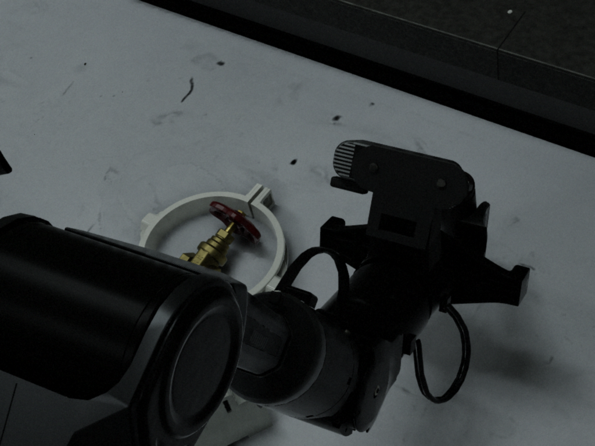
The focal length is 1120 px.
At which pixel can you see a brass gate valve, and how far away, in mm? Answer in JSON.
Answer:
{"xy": [218, 246], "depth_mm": 893}

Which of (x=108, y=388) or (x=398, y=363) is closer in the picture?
(x=108, y=388)

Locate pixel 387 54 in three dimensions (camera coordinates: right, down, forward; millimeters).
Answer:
(81, -151, 1006)

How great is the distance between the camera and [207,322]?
38.9 centimetres

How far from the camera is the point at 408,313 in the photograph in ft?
2.22

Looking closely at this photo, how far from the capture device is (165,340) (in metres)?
0.37

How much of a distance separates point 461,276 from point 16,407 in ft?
1.37

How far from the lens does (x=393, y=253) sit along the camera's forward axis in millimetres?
713

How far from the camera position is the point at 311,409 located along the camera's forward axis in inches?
23.03

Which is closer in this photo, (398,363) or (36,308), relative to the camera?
(36,308)

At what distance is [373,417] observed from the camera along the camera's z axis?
638 millimetres

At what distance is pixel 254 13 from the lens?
3.527ft

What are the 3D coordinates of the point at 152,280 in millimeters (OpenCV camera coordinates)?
(-50, 20, 387)

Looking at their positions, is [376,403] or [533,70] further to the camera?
[533,70]

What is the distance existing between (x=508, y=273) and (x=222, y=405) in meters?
0.21

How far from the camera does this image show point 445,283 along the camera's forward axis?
2.387 feet

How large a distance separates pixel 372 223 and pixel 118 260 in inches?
12.85

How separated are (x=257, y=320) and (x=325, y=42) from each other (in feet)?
1.95
